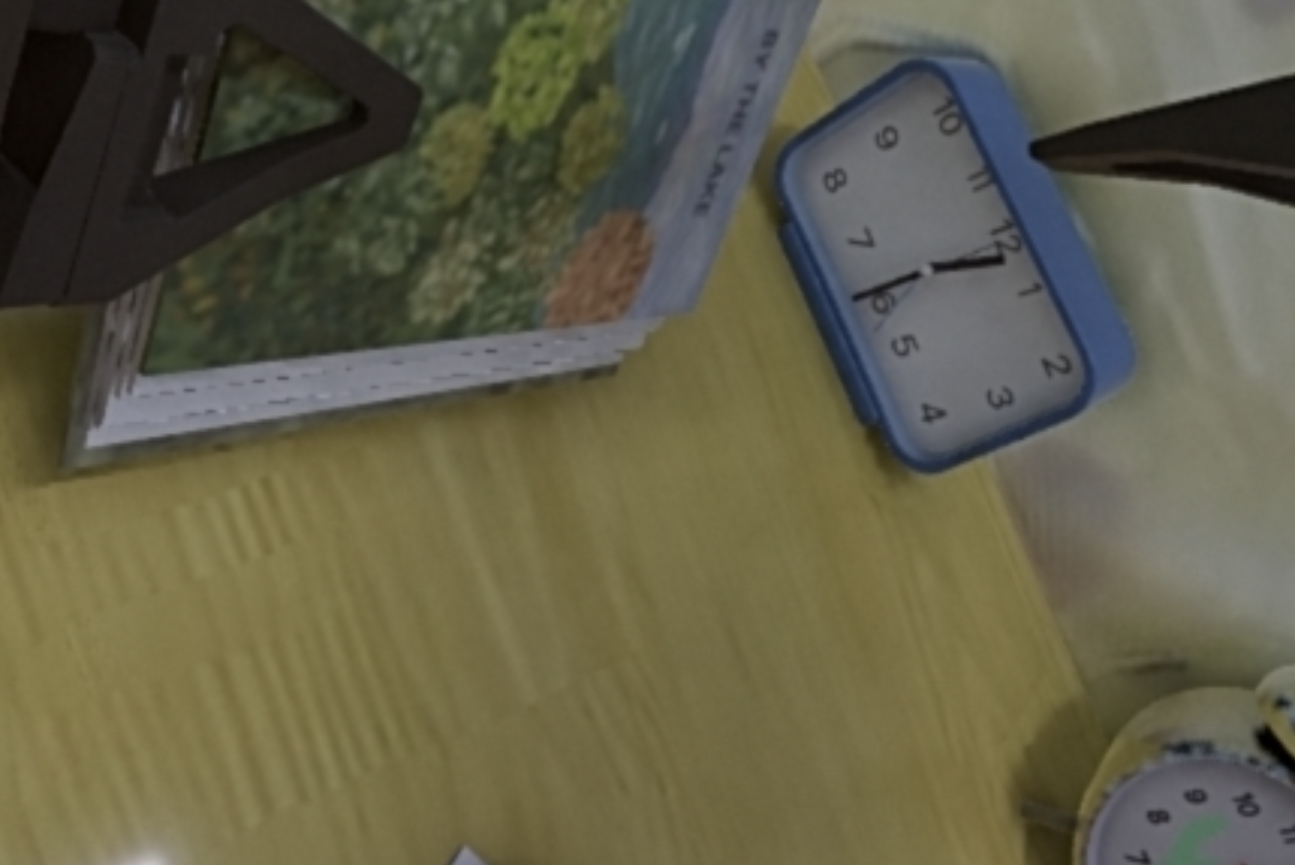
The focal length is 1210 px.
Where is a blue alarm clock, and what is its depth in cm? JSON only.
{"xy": [898, 245], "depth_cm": 47.3}
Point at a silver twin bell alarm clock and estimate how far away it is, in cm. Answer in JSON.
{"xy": [1239, 830], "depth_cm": 40.8}
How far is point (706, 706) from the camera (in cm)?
37.8
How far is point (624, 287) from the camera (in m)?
0.351
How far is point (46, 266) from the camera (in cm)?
18.9
